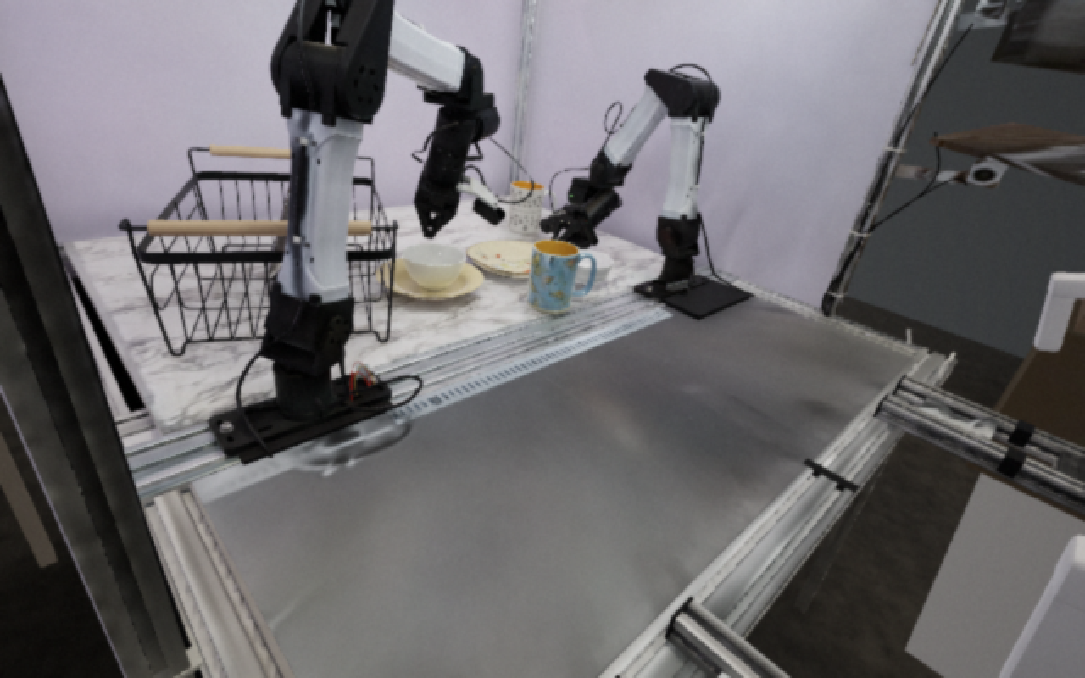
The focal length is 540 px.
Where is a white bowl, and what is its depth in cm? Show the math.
Location: (446, 260)
Endpoints: (406, 267), (462, 267)
Size in the image = 462 - 406 = 56 px
Physical size ≈ 9.9 cm
Depth = focal length * physical size / size in the image = 540 * 9.9 / 56 = 95.5 cm
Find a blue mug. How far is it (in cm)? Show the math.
Location: (553, 290)
Endpoints: (557, 313), (566, 242)
Size in the image = sqrt((566 - 557)^2 + (313 - 242)^2) = 72 px
Physical size ≈ 13.5 cm
Depth = focal length * physical size / size in the image = 540 * 13.5 / 72 = 101.2 cm
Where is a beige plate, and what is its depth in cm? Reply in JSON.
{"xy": [519, 255], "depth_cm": 122.0}
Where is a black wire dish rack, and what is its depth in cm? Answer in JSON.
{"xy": [241, 151], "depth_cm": 99.1}
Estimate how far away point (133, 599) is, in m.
0.31
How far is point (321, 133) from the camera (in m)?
0.54
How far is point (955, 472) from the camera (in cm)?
197.7
